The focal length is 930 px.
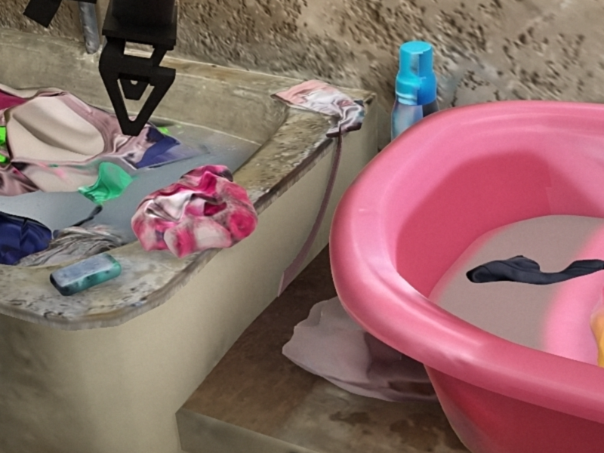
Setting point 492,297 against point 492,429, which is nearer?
point 492,429

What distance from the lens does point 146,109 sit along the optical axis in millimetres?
863

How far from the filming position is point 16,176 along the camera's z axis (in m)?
1.146

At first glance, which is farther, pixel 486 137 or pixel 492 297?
pixel 486 137

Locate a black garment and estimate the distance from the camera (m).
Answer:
[488, 272], 0.909 m

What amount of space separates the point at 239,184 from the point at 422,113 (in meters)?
0.250

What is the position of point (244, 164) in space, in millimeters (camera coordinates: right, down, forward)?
(-66, -71, 1062)

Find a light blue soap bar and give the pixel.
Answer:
(86, 270)

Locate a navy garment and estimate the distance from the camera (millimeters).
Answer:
[180,150], 1216 millimeters

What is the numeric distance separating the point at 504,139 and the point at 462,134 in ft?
0.168

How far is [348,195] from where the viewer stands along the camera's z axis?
0.840m

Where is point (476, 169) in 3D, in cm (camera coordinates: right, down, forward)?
(18.2, -5.9, 96.9)

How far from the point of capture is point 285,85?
48.74 inches

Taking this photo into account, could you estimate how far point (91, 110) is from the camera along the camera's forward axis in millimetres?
1302

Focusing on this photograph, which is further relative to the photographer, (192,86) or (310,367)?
(192,86)

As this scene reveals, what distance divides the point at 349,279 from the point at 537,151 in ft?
1.148

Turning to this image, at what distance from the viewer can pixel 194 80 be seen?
1.291 m

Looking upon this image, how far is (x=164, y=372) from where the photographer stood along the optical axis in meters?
0.895

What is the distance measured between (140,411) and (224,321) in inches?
5.23

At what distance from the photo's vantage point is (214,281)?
93.1 cm
